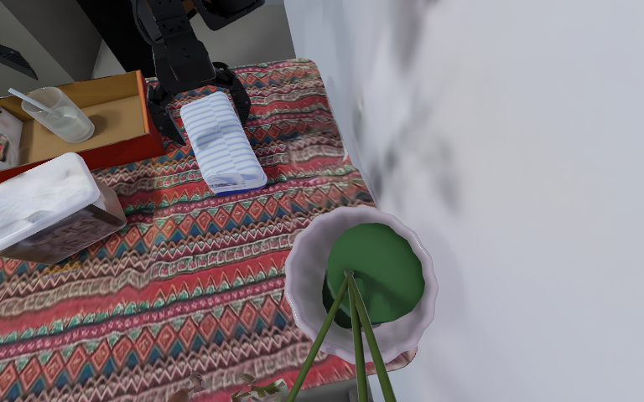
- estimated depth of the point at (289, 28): 208.6 cm
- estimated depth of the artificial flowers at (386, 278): 25.7 cm
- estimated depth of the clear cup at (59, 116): 55.5 cm
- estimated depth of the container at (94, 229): 48.6 cm
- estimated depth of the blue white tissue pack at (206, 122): 56.1 cm
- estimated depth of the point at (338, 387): 103.7 cm
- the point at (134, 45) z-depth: 96.2 cm
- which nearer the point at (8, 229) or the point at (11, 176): The point at (8, 229)
